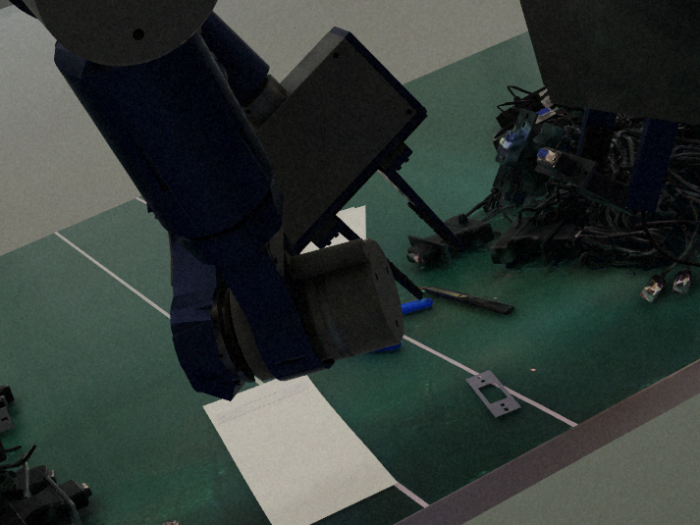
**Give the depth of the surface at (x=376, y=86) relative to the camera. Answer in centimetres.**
101.3 cm

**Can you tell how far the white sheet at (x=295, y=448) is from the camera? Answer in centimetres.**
114.6 cm

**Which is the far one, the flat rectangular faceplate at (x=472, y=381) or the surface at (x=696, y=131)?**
the surface at (x=696, y=131)

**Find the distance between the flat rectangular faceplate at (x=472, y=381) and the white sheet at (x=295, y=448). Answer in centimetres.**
15.3 cm

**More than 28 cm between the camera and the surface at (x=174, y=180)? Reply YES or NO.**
YES

